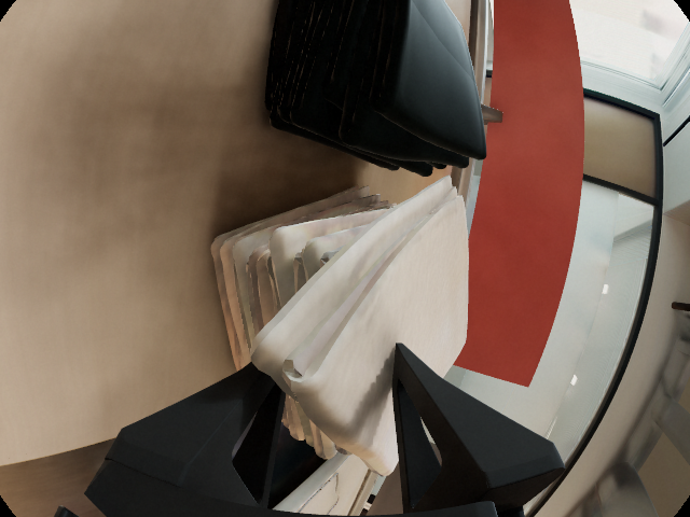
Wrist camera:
Query: At what distance from the camera does the point at column 169, row 236 appear?
Result: 13.2 cm
Query: Distance, the point at column 472, row 322 to the folded cream towel at column 317, row 333?
Result: 78.6 cm
Query: Depth to the folded black towel at column 426, row 49, please.
Result: 14.7 cm
Query: How far off is the folded cream towel at column 317, row 333 from whoever took this picture?
Result: 7.2 cm
Query: How far into the scene is the point at column 242, row 81, counting from the camera?
Result: 14.1 cm
Query: Depth to the point at column 222, row 175, please.
Result: 15.2 cm
